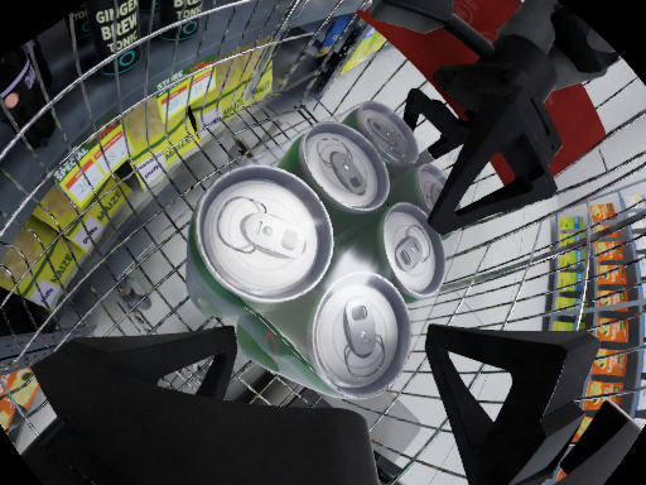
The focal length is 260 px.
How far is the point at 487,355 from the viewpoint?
6.3 centimetres

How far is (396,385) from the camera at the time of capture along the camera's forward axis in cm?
80.6

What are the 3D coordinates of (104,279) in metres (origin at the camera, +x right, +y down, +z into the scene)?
(-0.604, 0.103, 0.517)

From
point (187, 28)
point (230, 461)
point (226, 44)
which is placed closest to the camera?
point (230, 461)

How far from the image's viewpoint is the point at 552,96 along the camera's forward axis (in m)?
0.154

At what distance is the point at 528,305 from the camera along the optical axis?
134.4cm

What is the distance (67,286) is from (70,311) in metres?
0.273

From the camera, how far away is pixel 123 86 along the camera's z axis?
0.190m

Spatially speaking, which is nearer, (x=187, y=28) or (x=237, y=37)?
(x=187, y=28)

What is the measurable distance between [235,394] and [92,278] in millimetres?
522

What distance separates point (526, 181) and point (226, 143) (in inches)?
32.36

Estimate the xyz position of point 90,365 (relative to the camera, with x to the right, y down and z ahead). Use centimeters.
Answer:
(-4.6, 2.4, 3.1)

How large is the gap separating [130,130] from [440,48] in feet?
1.453

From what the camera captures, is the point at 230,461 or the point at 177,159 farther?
the point at 177,159

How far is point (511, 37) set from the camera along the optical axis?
0.096 meters

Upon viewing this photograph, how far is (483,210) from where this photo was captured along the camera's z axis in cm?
12.3

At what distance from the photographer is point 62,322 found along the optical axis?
1.398 ft
